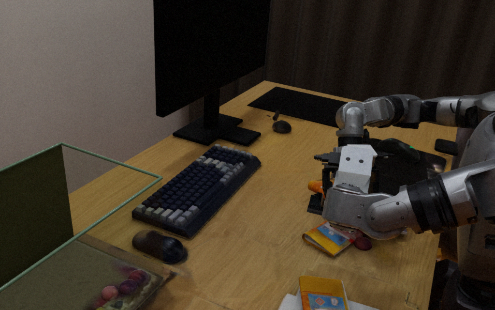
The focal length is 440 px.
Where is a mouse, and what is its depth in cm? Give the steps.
Position in the image: (277, 125)
Edges: (272, 126), (291, 126)
Span in the image = 291 - 272 = 19 px
Physical span ≈ 6.3 cm
Distance from the camera = focal length × physical span / span in the image = 440 × 6.3 / 19 = 145.9 cm
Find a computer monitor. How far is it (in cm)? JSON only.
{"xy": [196, 42], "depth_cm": 111.8}
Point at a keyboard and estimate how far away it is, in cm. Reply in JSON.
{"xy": [208, 185], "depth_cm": 104.3}
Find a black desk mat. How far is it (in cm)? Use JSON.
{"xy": [303, 102], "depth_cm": 168.9}
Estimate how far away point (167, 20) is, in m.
0.986
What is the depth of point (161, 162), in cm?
118.7
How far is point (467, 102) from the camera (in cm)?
88.7
